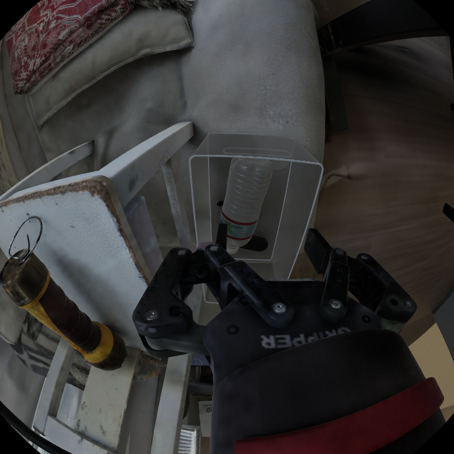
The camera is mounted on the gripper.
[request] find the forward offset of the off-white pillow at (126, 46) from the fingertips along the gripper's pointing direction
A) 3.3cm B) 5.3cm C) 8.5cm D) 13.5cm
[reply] D) 13.5cm
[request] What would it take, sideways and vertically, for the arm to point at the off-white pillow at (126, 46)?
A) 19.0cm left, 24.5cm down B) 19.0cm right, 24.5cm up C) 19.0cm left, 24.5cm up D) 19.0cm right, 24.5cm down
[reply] C) 19.0cm left, 24.5cm up
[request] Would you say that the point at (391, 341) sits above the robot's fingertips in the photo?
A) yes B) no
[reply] B) no
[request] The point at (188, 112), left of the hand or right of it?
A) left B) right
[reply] A) left
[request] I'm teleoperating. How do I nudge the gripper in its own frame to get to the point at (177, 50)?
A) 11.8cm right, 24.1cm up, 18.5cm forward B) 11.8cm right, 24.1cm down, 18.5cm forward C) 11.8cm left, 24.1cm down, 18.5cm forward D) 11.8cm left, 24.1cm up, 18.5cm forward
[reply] D) 11.8cm left, 24.1cm up, 18.5cm forward
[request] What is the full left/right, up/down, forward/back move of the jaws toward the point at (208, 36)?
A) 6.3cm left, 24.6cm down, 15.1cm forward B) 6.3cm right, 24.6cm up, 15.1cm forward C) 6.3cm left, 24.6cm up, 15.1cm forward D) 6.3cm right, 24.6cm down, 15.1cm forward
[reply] C) 6.3cm left, 24.6cm up, 15.1cm forward
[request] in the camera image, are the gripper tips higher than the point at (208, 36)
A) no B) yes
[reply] A) no
